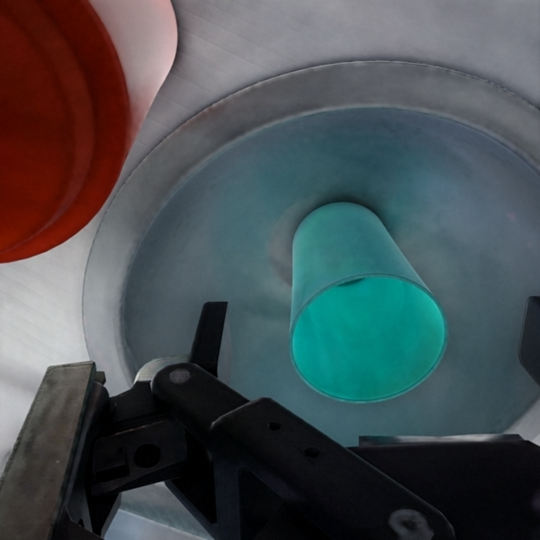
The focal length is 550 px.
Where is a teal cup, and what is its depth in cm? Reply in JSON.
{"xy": [349, 272], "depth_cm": 15.8}
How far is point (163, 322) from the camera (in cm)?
19.9
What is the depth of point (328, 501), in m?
0.076
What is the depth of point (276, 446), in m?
0.086
